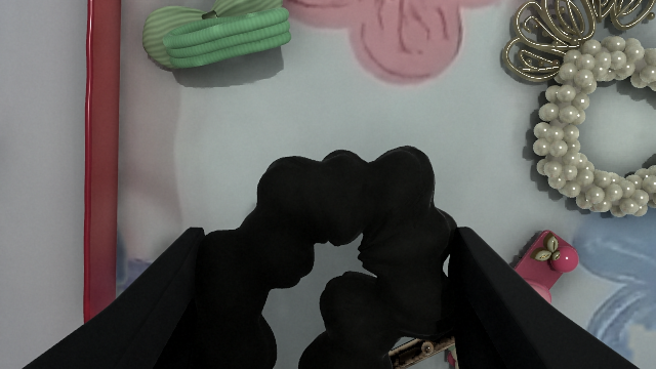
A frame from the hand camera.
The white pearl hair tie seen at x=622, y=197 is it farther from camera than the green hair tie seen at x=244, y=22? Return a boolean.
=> True
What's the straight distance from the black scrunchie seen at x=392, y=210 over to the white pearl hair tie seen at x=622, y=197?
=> 4.6 inches
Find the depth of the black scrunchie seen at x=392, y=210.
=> 4.6 inches
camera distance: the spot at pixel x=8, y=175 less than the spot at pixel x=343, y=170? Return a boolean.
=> False
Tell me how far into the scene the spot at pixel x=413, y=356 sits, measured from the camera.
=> 7.5 inches
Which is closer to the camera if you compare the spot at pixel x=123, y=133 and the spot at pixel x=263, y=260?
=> The spot at pixel x=263, y=260
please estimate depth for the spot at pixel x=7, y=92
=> 7.9 inches
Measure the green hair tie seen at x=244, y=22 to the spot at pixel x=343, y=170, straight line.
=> 2.8 inches
